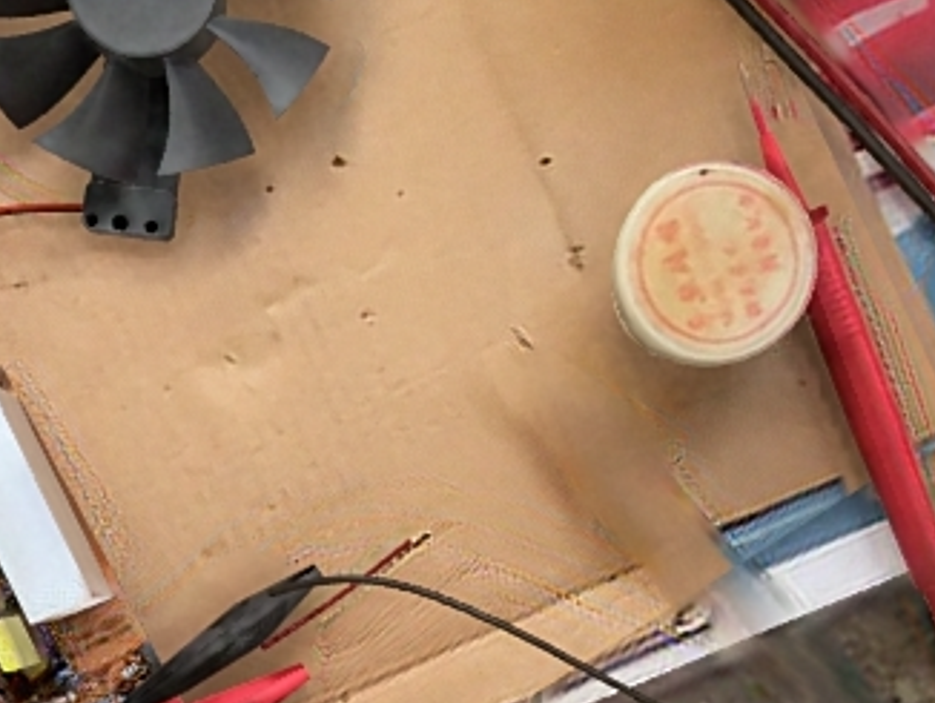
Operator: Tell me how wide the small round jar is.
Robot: 4.4cm.
